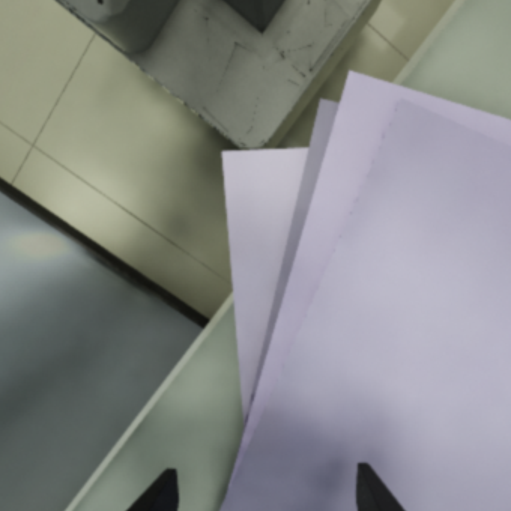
Q1. how far do the fingers have to go forward to get to the point at x=468, y=54
Measure in mm. Leave out the unit.
A1. 17

Q2. how far left or right do the fingers have to go to be in line with the point at x=468, y=54
Measure in mm. Leave out the unit. Positive means right.
A2. +57

Q3. In your own frame, how far and which ways do you need to move to touch the point at x=460, y=92, in mm? Leave out the unit. Count right and up and forward as positive.
A3. (+57, +117, +17)

